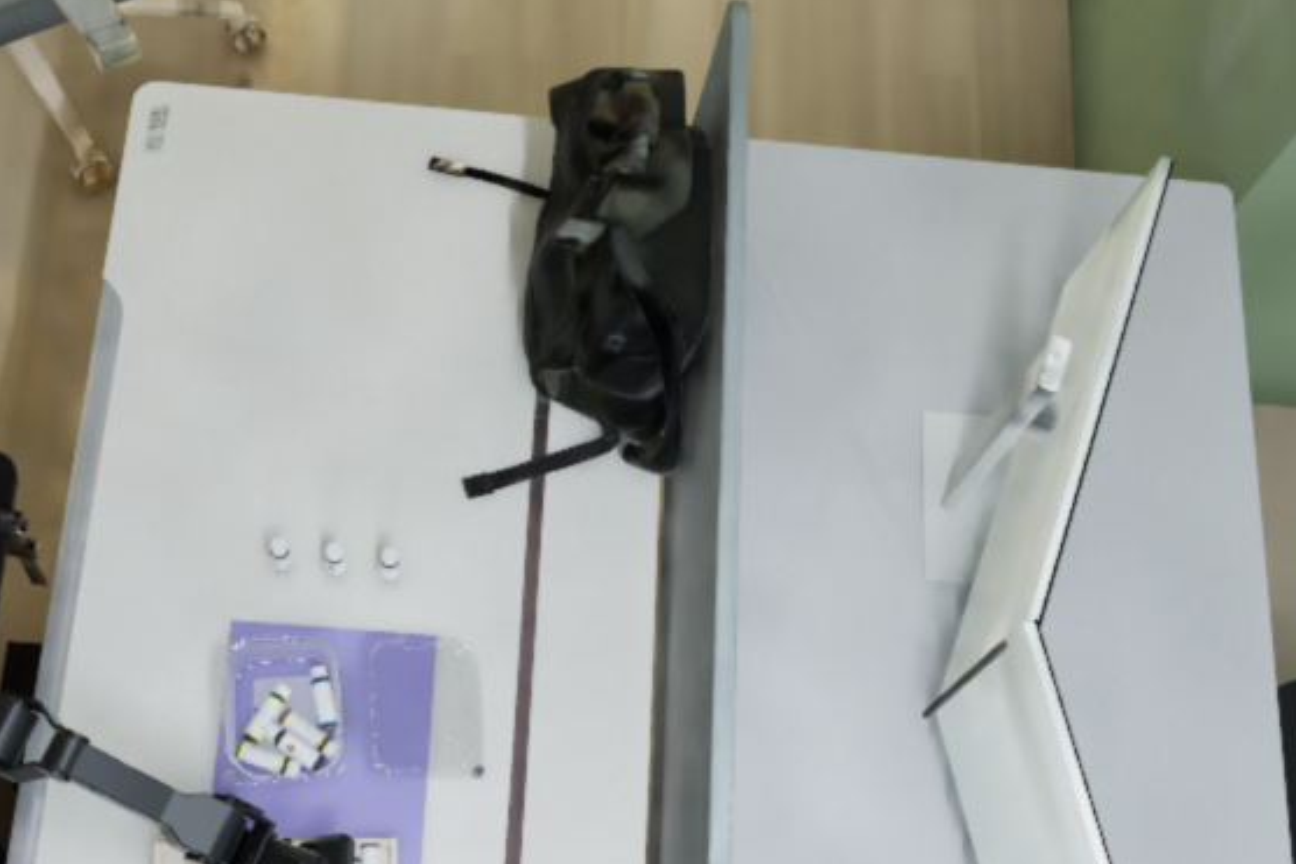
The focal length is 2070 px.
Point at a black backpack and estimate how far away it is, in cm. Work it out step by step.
Position in the image: (607, 229)
Edges: (563, 84), (601, 453)
Span in pixels = √((601 - 563)² + (453 - 84)²) = 371 px
Actual span ≈ 48.5 cm
Distance = focal length × actual span / span in pixels = 2070 × 48.5 / 371 = 270.6 cm
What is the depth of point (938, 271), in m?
2.885
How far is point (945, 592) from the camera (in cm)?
269.0
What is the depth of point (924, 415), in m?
2.787
